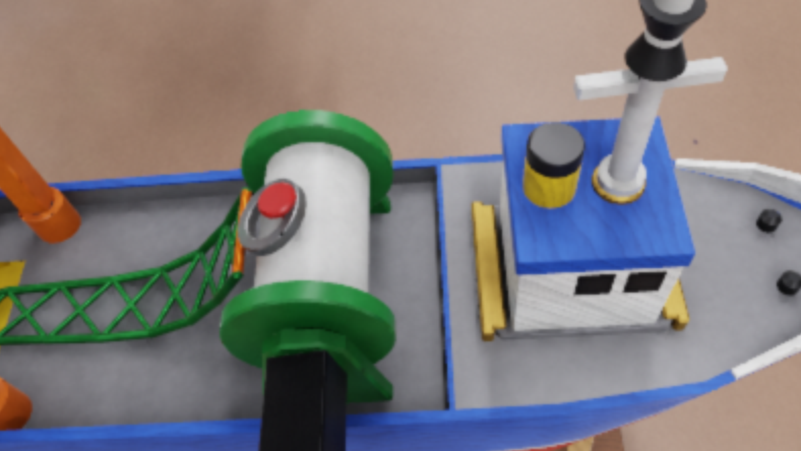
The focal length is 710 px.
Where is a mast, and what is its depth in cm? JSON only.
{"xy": [657, 72], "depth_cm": 17.6}
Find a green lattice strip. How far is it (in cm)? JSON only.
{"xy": [234, 238], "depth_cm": 24.6}
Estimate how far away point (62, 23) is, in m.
0.66
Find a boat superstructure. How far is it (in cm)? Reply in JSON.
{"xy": [549, 187], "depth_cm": 21.2}
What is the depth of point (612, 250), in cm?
21.2
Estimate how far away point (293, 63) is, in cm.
62.4
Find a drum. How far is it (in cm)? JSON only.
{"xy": [324, 261], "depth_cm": 22.4}
